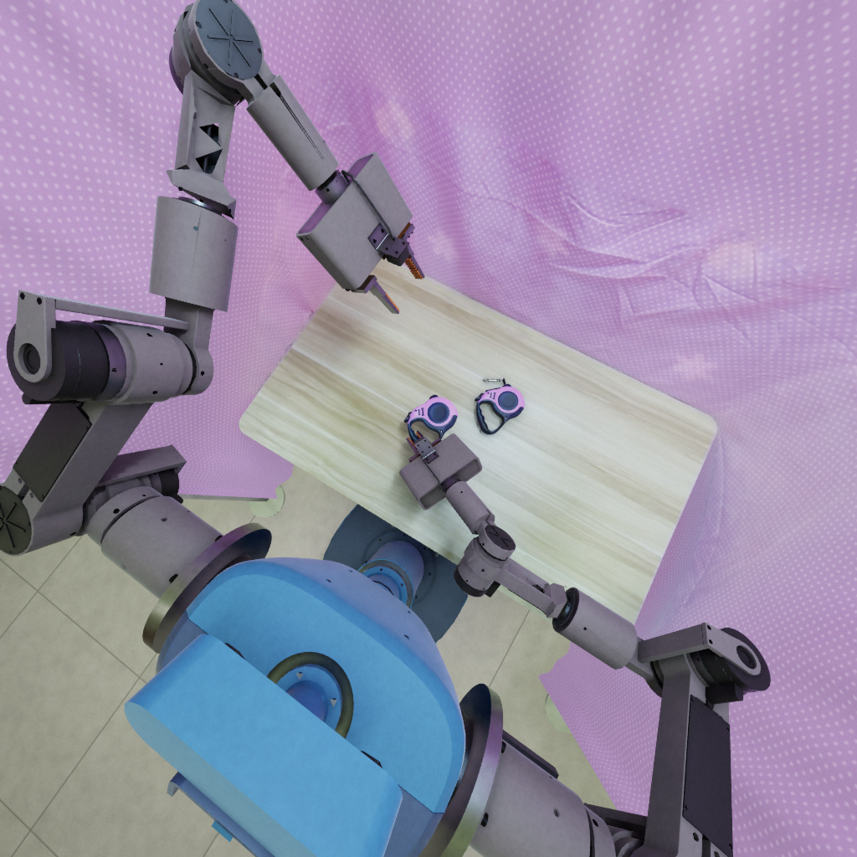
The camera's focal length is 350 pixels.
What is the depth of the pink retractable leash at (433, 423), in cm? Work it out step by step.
Real size ≈ 8.6 cm
Endpoints: (419, 405), (442, 436)
Size in pixels = √((442 − 419)² + (436 − 405)²) = 39 px
Depth = focal length × real size ÷ size in pixels = 350 × 8.6 ÷ 39 = 77.2 cm
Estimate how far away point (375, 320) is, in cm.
90.7
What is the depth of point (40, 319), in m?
0.260
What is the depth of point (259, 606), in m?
0.344
